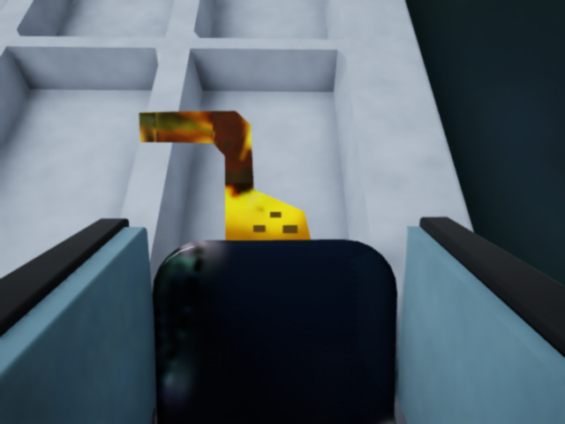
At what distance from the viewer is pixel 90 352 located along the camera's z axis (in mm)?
46

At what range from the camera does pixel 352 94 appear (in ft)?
0.465

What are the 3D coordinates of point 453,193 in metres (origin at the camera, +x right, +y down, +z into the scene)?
(0.045, -0.005, 0.119)

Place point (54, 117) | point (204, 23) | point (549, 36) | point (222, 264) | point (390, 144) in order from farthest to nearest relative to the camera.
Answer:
1. point (549, 36)
2. point (204, 23)
3. point (54, 117)
4. point (390, 144)
5. point (222, 264)

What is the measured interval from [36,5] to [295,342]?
0.562ft

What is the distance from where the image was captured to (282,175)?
5.58 inches

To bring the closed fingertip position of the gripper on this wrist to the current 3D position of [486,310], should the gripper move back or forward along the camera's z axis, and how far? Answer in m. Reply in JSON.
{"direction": "back", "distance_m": 0.029}

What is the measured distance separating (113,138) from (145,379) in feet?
0.343

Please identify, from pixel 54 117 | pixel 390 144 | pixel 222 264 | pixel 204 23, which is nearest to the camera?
pixel 222 264

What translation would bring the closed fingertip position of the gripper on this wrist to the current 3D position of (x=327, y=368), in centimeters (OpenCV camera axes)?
(0.8, 0.9, 0.0)

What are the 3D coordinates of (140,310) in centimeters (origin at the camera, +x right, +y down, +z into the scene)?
(-2.0, 1.4, 6.3)

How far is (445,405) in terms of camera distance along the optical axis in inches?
2.03

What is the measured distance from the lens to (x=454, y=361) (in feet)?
0.161

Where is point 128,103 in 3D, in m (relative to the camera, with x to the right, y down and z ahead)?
(-0.055, -0.038, 0.160)

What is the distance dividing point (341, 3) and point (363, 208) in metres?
0.094

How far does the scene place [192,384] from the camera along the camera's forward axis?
7.0 cm

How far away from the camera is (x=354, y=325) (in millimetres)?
70

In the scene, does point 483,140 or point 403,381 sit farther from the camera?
point 483,140

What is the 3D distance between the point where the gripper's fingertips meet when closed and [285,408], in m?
0.015

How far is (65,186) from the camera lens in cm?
13.8

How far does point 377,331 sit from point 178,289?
31 mm

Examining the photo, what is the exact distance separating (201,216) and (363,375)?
7.5cm

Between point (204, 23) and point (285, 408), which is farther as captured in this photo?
point (204, 23)

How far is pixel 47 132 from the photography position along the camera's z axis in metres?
0.151

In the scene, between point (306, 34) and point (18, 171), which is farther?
point (306, 34)

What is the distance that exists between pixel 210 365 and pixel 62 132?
114 millimetres

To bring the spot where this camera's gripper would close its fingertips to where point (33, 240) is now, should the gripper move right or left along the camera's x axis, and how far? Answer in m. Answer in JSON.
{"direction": "left", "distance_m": 0.069}
